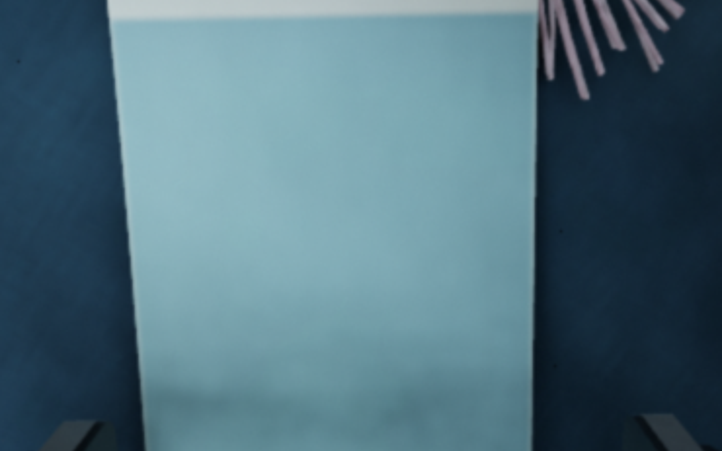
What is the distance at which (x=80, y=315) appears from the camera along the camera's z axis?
15.9 cm

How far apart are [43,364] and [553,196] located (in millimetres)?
94

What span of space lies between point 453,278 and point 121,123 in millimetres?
61

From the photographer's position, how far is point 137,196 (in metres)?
0.153

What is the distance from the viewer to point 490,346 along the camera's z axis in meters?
0.157

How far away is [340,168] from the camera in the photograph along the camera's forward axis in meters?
0.151

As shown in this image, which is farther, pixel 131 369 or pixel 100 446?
pixel 131 369

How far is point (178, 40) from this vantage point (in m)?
0.146

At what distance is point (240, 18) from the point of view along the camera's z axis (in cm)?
14.5

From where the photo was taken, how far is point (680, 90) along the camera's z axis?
151 millimetres

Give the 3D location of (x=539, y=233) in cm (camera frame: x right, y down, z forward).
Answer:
(3.1, 0.1, 15.7)

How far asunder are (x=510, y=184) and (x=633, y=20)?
1.33 inches

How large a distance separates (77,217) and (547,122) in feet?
0.268

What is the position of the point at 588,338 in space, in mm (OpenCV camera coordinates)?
(41, 21, 161)

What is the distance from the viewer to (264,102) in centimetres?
14.8

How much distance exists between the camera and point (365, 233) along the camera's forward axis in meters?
0.153

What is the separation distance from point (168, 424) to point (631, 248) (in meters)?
0.087

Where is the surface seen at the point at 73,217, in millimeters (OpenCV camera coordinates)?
(-49, -1, 155)
